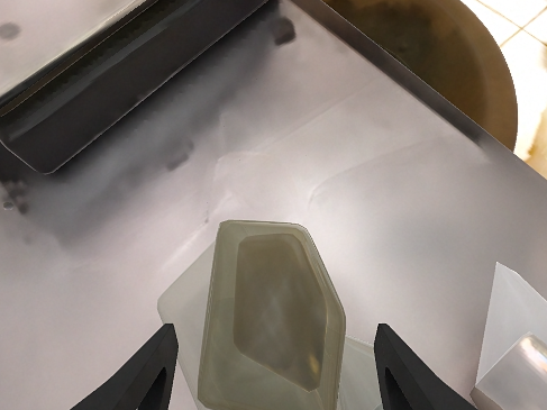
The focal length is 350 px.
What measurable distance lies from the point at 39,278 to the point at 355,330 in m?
0.174

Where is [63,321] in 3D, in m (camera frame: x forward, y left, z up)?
(0.186, 0.111, -0.062)

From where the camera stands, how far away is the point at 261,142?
226 millimetres

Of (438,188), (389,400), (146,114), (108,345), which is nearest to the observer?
(389,400)

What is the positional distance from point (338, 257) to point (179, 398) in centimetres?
10.8

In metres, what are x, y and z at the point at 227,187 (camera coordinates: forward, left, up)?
(0.215, 0.027, 0.010)

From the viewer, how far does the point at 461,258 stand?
0.629 ft

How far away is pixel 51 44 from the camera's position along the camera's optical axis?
0.201 m

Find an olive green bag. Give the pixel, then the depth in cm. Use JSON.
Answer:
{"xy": [297, 358], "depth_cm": 11.6}

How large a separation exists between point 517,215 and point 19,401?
282 mm

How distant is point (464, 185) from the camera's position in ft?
0.686

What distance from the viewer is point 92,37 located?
0.204 meters

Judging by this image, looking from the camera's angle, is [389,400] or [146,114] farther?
[146,114]

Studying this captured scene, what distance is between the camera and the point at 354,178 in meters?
0.214

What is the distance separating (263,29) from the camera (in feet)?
0.868

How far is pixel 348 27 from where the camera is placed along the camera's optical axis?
0.861 ft

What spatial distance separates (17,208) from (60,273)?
0.052m

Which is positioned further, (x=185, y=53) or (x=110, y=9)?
(x=185, y=53)
